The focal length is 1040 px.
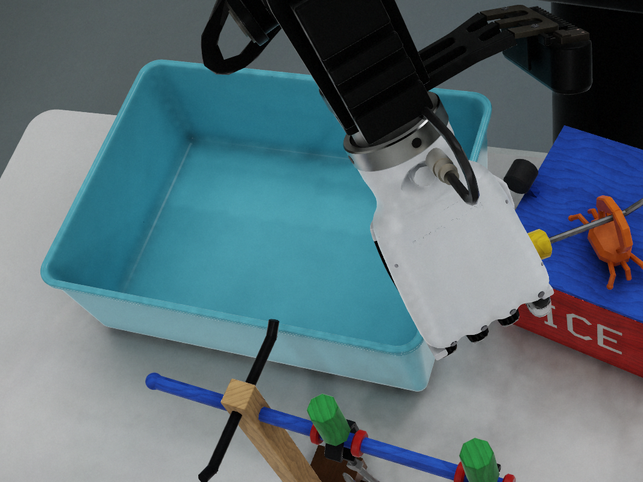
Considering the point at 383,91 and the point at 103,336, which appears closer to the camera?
the point at 383,91

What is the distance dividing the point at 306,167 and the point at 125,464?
300mm

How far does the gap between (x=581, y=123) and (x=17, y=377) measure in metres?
0.611

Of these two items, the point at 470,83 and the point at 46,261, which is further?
the point at 470,83

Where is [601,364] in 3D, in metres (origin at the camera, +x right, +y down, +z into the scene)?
(0.208, 0.092, 0.774)

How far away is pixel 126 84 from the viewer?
6.845 feet

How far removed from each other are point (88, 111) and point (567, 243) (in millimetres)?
1503

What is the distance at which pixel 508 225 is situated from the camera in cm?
57.3

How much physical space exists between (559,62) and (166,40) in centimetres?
170.7

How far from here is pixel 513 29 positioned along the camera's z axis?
20.51 inches

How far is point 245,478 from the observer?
31.21 inches

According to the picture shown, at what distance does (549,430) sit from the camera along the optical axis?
29.81 inches

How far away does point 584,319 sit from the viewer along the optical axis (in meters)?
0.733

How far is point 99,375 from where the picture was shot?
0.872m

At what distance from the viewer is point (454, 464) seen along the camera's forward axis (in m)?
0.558

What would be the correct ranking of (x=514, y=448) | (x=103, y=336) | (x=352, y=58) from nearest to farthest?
(x=352, y=58) → (x=514, y=448) → (x=103, y=336)

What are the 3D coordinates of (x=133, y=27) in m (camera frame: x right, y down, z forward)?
(-0.390, -0.443, 2.171)
